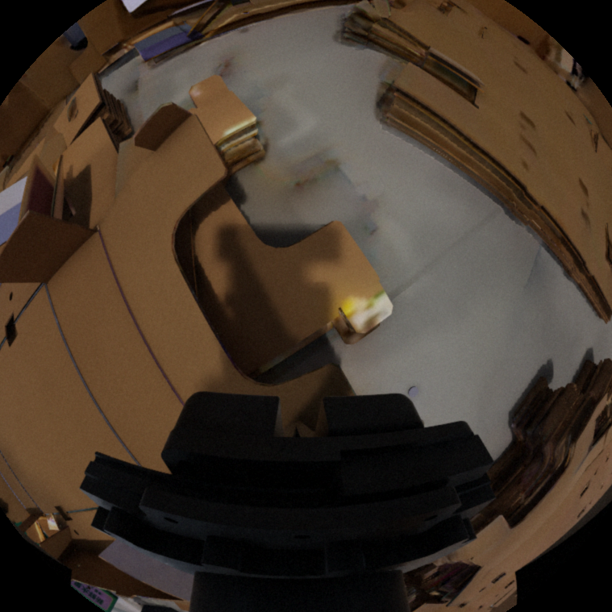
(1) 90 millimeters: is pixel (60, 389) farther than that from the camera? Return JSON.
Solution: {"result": true}
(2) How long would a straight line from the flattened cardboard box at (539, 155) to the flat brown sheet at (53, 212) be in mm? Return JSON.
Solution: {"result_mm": 585}
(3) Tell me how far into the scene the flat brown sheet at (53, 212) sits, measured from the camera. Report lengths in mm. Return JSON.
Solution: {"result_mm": 126}
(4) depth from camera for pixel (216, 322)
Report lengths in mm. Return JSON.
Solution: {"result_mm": 192}
